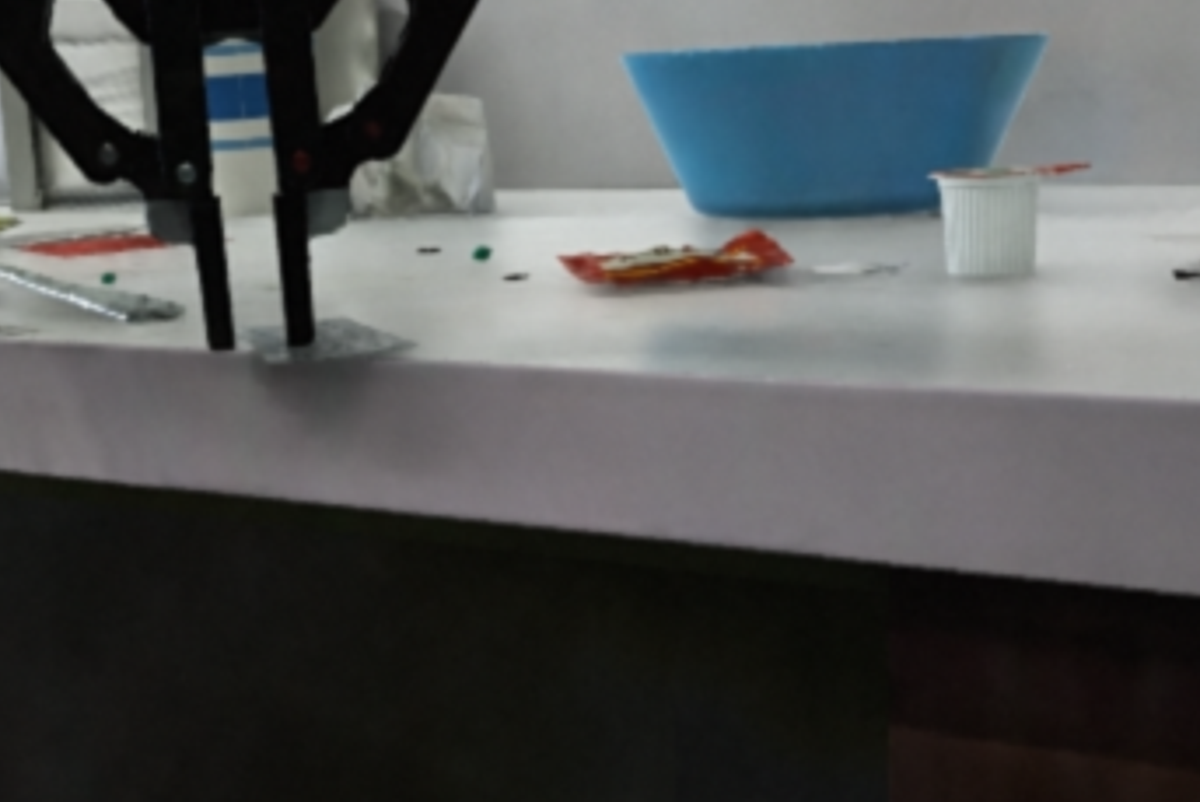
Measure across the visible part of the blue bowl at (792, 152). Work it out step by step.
True size ≈ 14.1 cm
Opposite edges: (658, 139), (1010, 122)
Size in the image = √((1010 - 658)² + (139 - 122)²) = 352 px
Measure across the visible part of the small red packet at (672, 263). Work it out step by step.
True size ≈ 6.8 cm
Opposite edges: (574, 276), (783, 249)
Size in the image = √((783 - 574)² + (276 - 249)²) = 211 px
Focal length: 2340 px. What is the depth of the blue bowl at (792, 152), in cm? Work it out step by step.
Depth = focal length × true size / size in the image = 2340 × 14.1 / 352 = 93.7 cm
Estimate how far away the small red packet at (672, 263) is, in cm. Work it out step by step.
Depth = focal length × true size / size in the image = 2340 × 6.8 / 211 = 75.4 cm
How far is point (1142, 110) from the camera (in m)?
1.040
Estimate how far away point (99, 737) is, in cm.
95.4
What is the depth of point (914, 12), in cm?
109.7
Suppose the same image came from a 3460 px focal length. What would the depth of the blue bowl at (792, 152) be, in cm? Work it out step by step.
Depth = focal length × true size / size in the image = 3460 × 14.1 / 352 = 138.6 cm
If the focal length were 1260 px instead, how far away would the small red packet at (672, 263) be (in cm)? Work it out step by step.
Depth = focal length × true size / size in the image = 1260 × 6.8 / 211 = 40.6 cm
